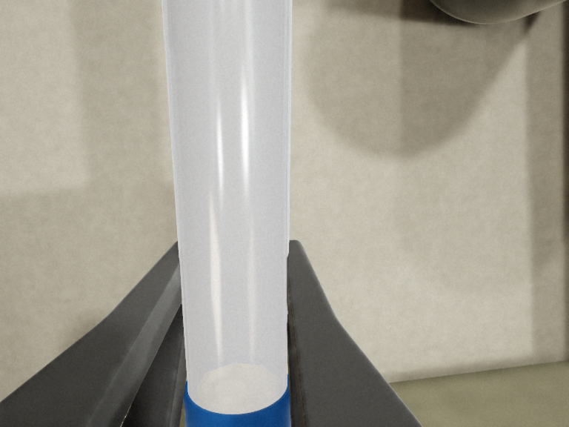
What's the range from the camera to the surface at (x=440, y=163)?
About 0.181 m
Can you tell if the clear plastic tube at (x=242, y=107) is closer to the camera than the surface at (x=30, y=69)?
Yes
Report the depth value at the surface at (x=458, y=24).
About 0.170 m
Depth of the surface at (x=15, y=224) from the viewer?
About 0.187 m
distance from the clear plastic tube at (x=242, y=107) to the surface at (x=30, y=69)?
About 0.133 m
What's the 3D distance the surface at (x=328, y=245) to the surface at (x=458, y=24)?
About 0.099 m
